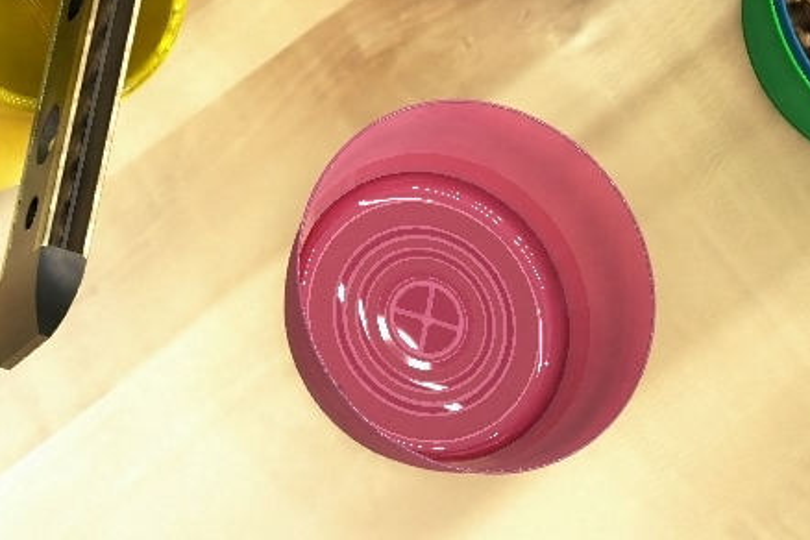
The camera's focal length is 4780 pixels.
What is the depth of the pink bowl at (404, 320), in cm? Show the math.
Physical span: about 11.6 cm
Edge pixels: (297, 232), (650, 350)
Apparent span = sqrt((650 - 297)^2 + (350 - 232)^2) = 372 px
Depth = focal length * physical span / apparent span = 4780 * 11.6 / 372 = 149.1 cm
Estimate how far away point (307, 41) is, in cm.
153.5
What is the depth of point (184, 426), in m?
1.479
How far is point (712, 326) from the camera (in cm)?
155.0
